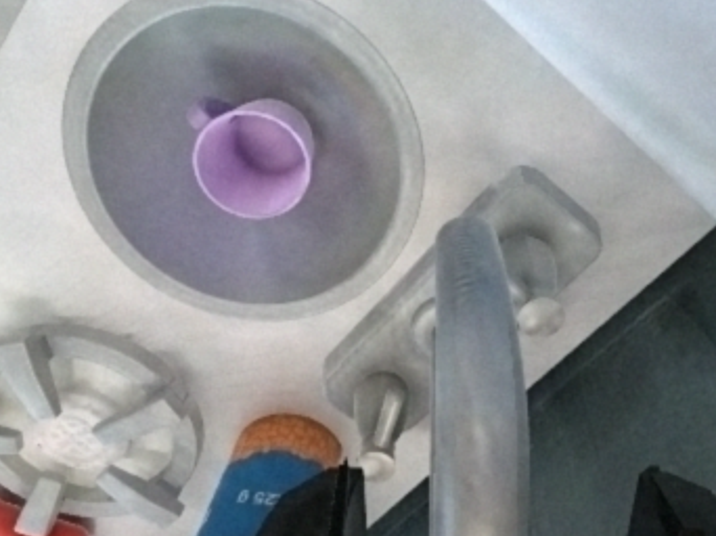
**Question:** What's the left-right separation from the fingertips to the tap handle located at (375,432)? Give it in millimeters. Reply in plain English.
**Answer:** The side-to-side move that centers the gripper on the tap handle located at (375,432) is 35mm to the left.

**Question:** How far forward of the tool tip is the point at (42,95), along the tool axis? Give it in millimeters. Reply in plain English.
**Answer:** Looking down the gripper's axis, the fingertips are behind the point at (42,95) by 156mm.

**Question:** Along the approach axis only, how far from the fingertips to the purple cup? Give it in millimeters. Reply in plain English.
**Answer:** The along-axis distance from the fingertips to the purple cup works out to 191mm.

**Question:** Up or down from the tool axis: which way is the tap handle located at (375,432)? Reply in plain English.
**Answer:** For pointing at the tap handle located at (375,432), the required vertical shift in the tool frame is down.

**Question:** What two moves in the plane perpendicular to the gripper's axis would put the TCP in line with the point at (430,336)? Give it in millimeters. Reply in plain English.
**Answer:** The sideways and vertical offset from the gripper's axis to the point at (430,336) is 11mm to the left and 58mm down.

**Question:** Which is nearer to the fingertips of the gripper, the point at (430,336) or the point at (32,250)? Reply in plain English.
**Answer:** Of the point at (430,336) and the point at (32,250), the one with less distance to the fingertips is the point at (430,336).

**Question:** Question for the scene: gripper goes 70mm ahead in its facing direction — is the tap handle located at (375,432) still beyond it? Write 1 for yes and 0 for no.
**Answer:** 1

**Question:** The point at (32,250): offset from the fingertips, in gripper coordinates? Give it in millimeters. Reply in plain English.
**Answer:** In the end effector's own frame, reaching the point at (32,250) takes a move of 204mm to the left, 23mm down and 156mm forward.

